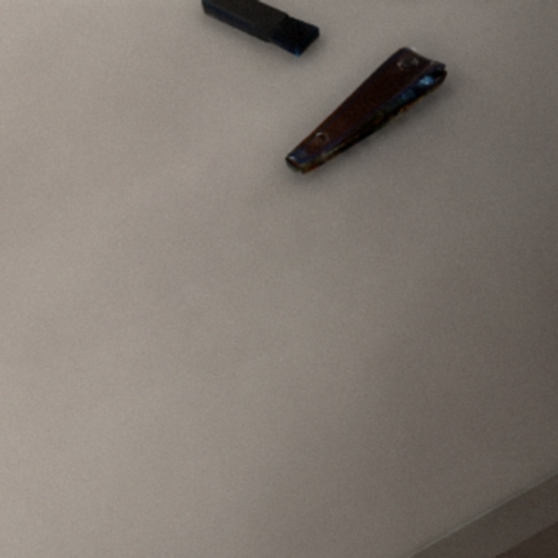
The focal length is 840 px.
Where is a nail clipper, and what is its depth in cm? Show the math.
Pixel: (348, 124)
Edges: (307, 172), (429, 56)
Size in the image = sqrt((429 - 307)^2 + (172 - 56)^2) = 168 px
Actual size: about 4.6 cm
Depth = focal length * actual size / size in the image = 840 * 4.6 / 168 = 23.0 cm
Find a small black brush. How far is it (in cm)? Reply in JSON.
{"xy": [287, 35], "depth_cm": 26.2}
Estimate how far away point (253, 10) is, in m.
0.274
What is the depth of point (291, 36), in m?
0.261
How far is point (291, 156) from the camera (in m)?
0.225
